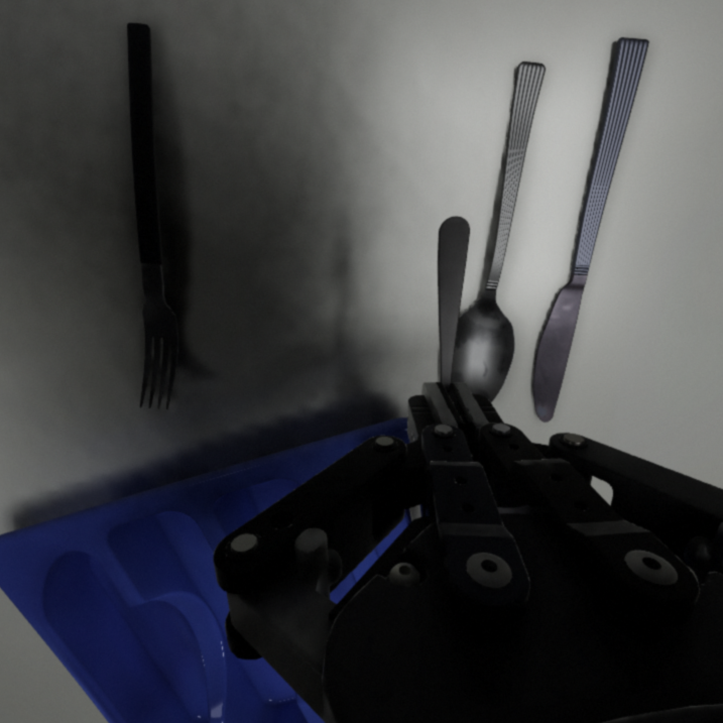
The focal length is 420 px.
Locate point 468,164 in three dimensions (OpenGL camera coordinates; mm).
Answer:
(57, 105, -225)

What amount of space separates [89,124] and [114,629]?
1.100 ft

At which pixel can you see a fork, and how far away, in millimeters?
(140, 68), 203 millimeters

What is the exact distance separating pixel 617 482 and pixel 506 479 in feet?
0.09

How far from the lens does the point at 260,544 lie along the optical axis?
0.08 meters

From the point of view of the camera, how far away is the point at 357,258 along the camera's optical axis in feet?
0.79

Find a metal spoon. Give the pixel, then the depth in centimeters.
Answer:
[449, 250], 14.6 centimeters

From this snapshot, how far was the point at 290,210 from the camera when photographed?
23.1cm

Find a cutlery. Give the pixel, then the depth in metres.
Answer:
[626,48], 0.206 metres

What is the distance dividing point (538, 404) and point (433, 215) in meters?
0.14

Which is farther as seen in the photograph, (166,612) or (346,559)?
(166,612)

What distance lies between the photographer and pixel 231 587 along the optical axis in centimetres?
7.6

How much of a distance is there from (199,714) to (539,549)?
42.1cm

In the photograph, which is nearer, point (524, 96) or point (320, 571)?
point (320, 571)

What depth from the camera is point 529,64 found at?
0.685ft

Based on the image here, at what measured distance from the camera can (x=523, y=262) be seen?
0.24 m

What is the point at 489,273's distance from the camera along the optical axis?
236mm

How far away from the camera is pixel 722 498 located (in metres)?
0.09

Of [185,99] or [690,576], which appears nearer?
[690,576]

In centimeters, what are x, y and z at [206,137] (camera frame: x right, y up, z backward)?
(-8.1, 11.7, -21.9)
